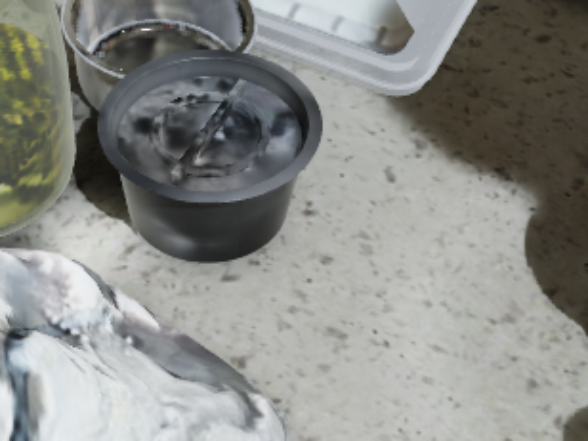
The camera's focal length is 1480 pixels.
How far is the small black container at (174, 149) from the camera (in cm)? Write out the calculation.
Physical span ~ 9.9 cm
Edges: (179, 51), (260, 248)
Span in pixels = sqrt((260 - 179)**2 + (248 - 51)**2) = 213 px
Depth = focal length * physical span / span in pixels = 1480 * 9.9 / 213 = 68.8 cm
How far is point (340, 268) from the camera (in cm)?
67.2
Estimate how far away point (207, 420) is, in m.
0.58
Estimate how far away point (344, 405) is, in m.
0.62
